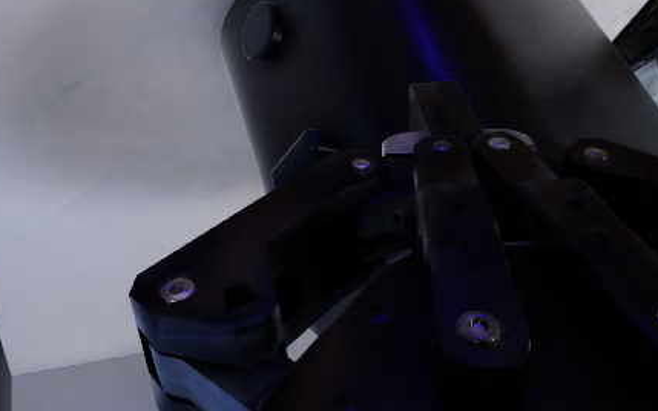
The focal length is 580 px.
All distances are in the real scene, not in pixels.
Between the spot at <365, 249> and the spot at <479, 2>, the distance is 7 inches.
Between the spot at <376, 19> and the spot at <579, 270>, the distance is 7 inches.
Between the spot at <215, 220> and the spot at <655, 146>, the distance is 14 inches.
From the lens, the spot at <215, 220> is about 21 inches away.
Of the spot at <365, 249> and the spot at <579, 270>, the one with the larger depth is the spot at <365, 249>.
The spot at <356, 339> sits 3 inches from the camera.
